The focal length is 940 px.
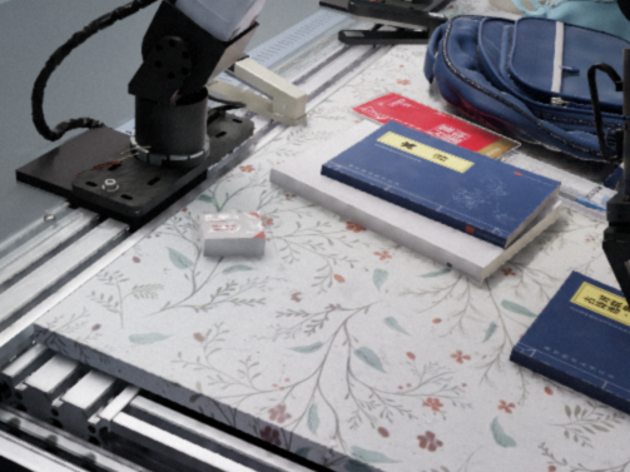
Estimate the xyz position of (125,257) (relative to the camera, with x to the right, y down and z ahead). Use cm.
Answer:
(-14.6, 1.6, 72.1)

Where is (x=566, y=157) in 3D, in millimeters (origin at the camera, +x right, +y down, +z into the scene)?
(259, -81, 963)

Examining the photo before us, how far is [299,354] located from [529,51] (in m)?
0.549

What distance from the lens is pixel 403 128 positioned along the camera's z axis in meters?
0.912

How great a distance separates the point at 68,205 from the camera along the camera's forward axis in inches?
31.01

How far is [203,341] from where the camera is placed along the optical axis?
645 millimetres

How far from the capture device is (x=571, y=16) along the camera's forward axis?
1.237 metres

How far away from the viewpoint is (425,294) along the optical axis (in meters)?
0.723

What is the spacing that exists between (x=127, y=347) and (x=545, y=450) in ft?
0.926

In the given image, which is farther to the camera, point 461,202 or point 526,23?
point 526,23

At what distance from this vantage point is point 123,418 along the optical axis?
603 millimetres

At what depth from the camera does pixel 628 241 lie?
64.2 cm

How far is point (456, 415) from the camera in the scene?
609mm

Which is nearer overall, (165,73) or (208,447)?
(208,447)

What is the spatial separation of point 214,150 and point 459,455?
1.276 feet

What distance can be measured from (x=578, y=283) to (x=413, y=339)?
15.5cm

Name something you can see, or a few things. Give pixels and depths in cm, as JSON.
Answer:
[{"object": "black stapler", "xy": [365, 36], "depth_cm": 117.9}, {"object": "small white box", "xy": [227, 244], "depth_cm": 72.7}, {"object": "white book", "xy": [441, 246], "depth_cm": 75.7}]
